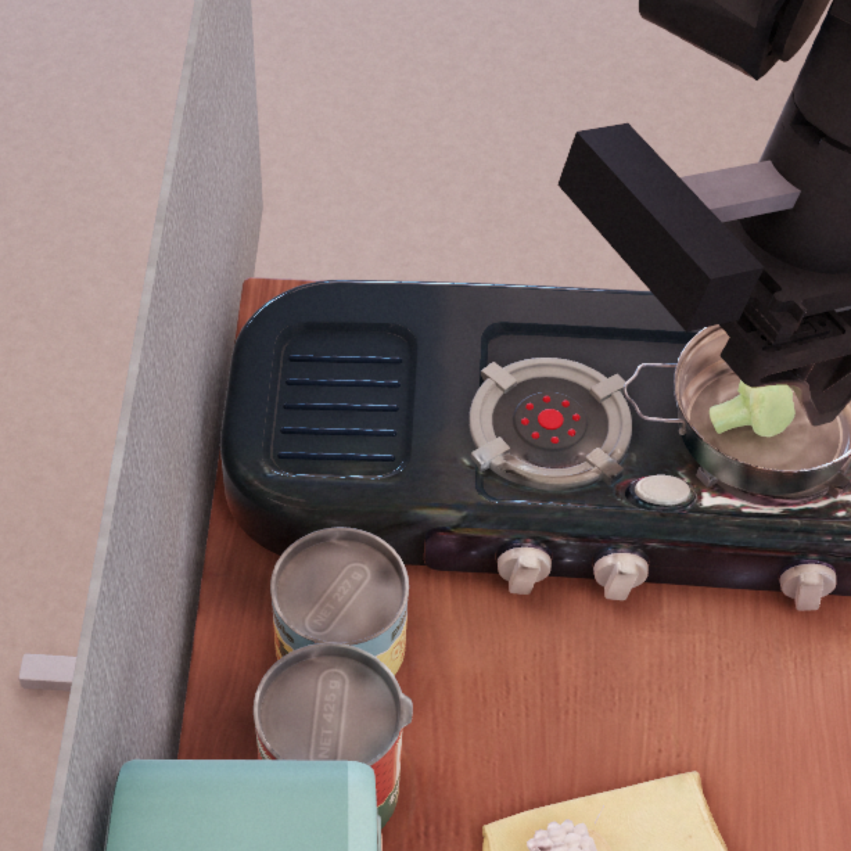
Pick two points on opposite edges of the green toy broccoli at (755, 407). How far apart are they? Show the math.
Actual span ~ 3.7 cm
Edge pixels: (716, 405), (794, 410)
Span in the image = sqrt((794 - 716)**2 + (410 - 405)**2) = 78 px
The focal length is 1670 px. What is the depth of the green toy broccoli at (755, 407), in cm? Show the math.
Distance from the camera = focal length * actual span / span in the image = 1670 * 3.7 / 78 = 79.2 cm
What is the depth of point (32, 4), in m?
2.20
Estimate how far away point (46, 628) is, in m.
1.69
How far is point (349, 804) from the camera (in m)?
0.62
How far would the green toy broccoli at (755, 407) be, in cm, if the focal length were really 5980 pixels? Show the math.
Distance from the camera = focal length * actual span / span in the image = 5980 * 3.7 / 78 = 283.7 cm
